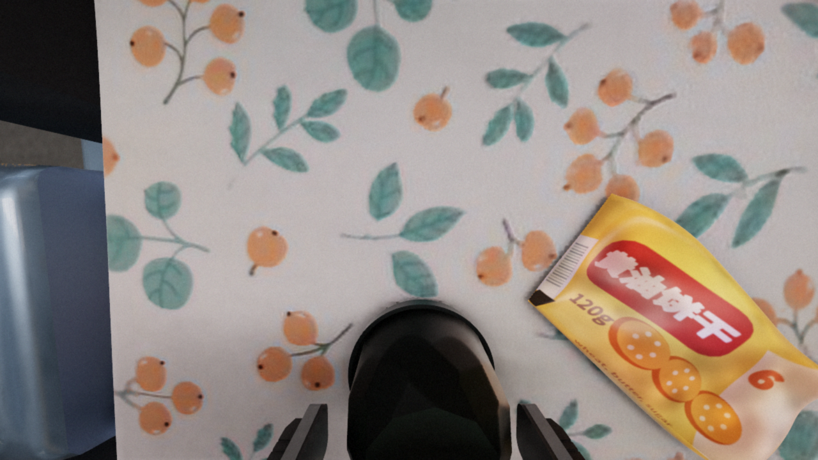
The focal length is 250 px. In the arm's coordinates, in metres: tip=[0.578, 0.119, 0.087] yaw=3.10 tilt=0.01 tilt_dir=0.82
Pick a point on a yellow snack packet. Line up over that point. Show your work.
Yellow snack packet: at (620, 264)
Spot straight below the gripper: (418, 365)
Gap right in the picture ≈ 0.111 m
Gap up in the picture ≈ 0.066 m
Picture right, in the arm's axes = (cos(yaw), sin(yaw)) = (cos(3.10), sin(3.10)) = (-0.999, 0.042)
Picture up, in the arm's axes = (-sin(yaw), cos(yaw)) = (-0.042, -0.999)
Move = gap right × picture right + gap up × picture up = 0.111 × (-0.999, 0.042) + 0.066 × (-0.042, -0.999) = (-0.114, -0.061) m
Target = tip + move = (0.578, 0.119) + (-0.114, -0.061) = (0.464, 0.058) m
Length of the move = √((-0.114)² + (-0.061)²) = 0.129 m
Already lined up (within 0.02 m)? 0.129 ≥ 0.02, so no
